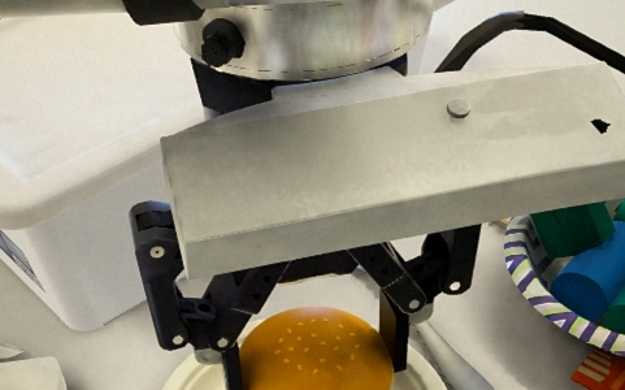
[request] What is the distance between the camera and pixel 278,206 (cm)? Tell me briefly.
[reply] Roughly 23.8cm from the viewpoint.
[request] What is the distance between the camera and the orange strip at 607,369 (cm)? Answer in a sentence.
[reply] That's 47.5cm.
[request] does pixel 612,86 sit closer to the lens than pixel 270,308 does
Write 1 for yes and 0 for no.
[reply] 1
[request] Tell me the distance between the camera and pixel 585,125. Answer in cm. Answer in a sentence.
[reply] It's roughly 26.1cm from the lens.
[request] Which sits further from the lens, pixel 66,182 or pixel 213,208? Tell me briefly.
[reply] Pixel 66,182.
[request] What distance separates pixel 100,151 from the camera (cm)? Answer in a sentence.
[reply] Pixel 100,151 sits about 45.0cm away.
